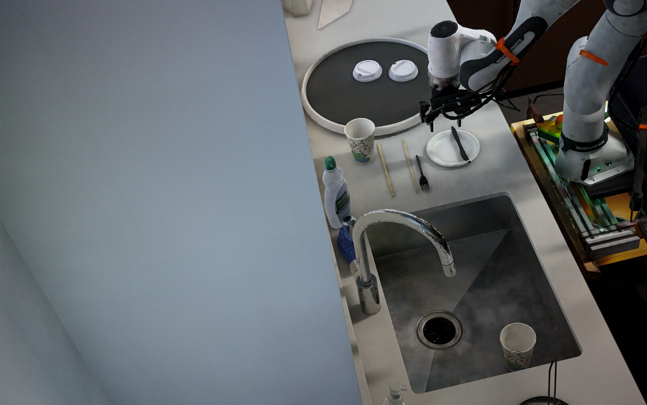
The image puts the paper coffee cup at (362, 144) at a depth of two hundred fifty-six centimetres.
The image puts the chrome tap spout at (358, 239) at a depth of two hundred seven centimetres.
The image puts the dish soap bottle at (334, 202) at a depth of two hundred forty centimetres.
